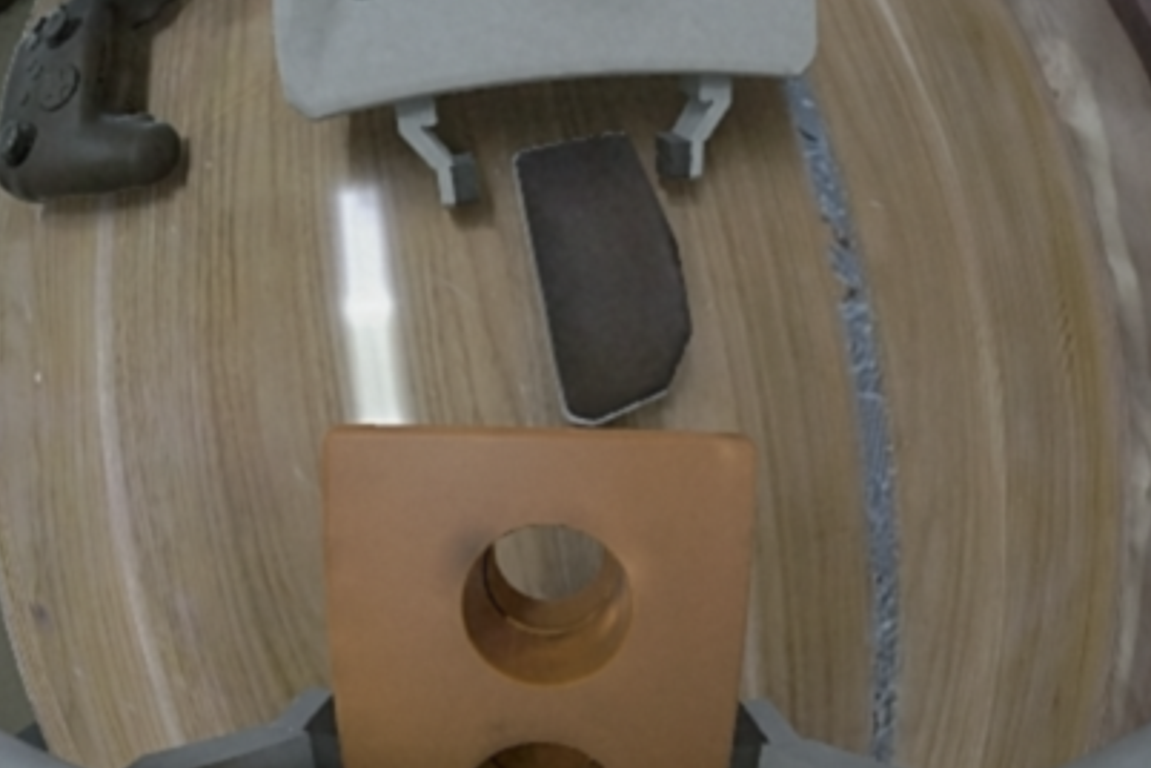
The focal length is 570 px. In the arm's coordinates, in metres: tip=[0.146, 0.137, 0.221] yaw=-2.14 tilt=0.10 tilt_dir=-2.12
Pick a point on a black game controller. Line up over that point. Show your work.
Black game controller: pixel (101, 153)
Where the gripper would land: (512, 559)
Offset right in the picture: about -0.188 m
Offset up in the picture: about 0.168 m
Picture right, in the arm's axes = (cos(yaw), sin(yaw)) = (cos(-2.14), sin(-2.14)) = (-0.539, -0.842)
Picture up, in the arm's axes = (-sin(yaw), cos(yaw)) = (0.842, -0.539)
Move = offset right * picture right + offset up * picture up = -0.188 * (-0.539, -0.842) + 0.168 * (0.842, -0.539) = (0.243, 0.068) m
Target = tip + move = (0.146, 0.137) + (0.243, 0.068) = (0.389, 0.205) m
Length of the move = sqrt(0.243^2 + 0.068^2) = 0.252 m
Already lined up (within 0.02 m)? 0.252 >= 0.02, so no
